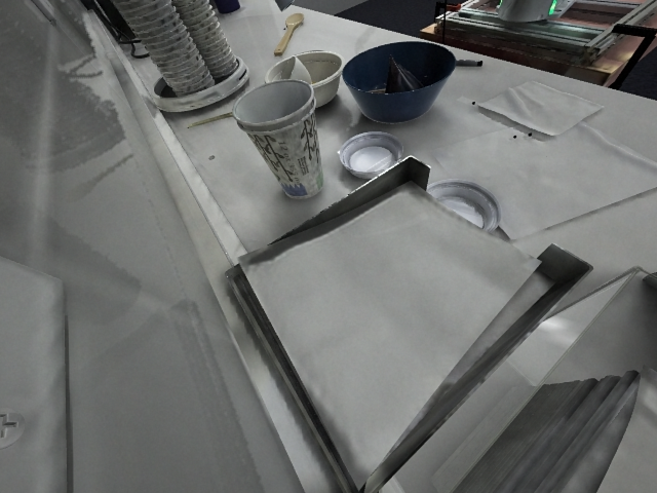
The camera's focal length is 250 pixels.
Q: The surface at (18, 119) — depth? Answer in a sentence.
A: The image puts the surface at (18, 119) at a depth of 4.1 in.
Q: What's the spatial distance between the napkins at (396, 259) and the small white plastic lid at (379, 156)? Answer in a sentence.
A: A string stretched from the napkins at (396, 259) to the small white plastic lid at (379, 156) would measure 9.6 in.
Q: How far is the small white plastic lid at (379, 156) from where the picture was taken? Answer in a sentence.
A: The small white plastic lid at (379, 156) appears at a camera distance of 14.4 in.
Q: How far into the scene is the napkins at (396, 259), counting from the camera? Answer in a sentence.
A: The distance between the lens and the napkins at (396, 259) is 6.7 in.
Q: How much distance separates the camera from the white paper napkin at (498, 159)? Answer in a sentence.
A: The camera depth at the white paper napkin at (498, 159) is 12.5 in.
Q: How much distance separates the camera from the dark blue bowl at (376, 64)? Answer in a sentence.
A: The z-distance from the camera to the dark blue bowl at (376, 64) is 17.5 in.
